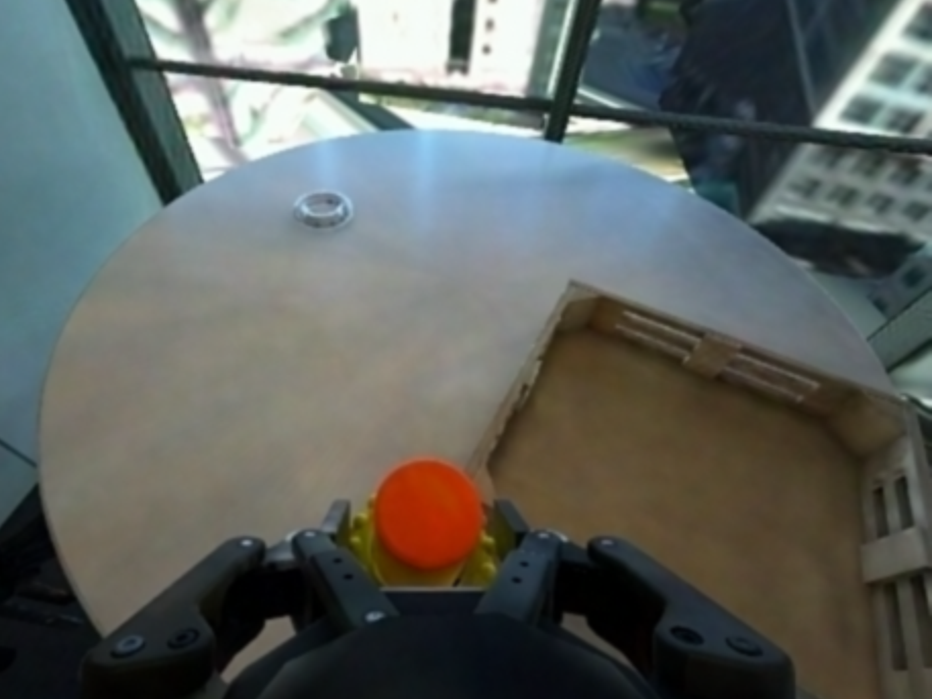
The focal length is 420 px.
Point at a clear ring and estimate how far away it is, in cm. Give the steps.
Position in the image: (327, 198)
Opposite edges: (294, 210), (352, 210)
Size in pixels = 352 - 294 = 58 px
Actual size ~ 8.0 cm
Distance from the camera = focal length * actual size / size in pixels = 420 * 8.0 / 58 = 57.9 cm
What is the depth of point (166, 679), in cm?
8.2
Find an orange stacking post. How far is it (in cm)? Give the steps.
Position in the image: (445, 532)
Opposite edges: (373, 523), (481, 523)
Size in pixels = 481 - 373 = 108 px
Actual size ~ 3.8 cm
Distance from the camera = focal length * actual size / size in pixels = 420 * 3.8 / 108 = 14.8 cm
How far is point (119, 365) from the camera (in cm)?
43.0
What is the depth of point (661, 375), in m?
0.43
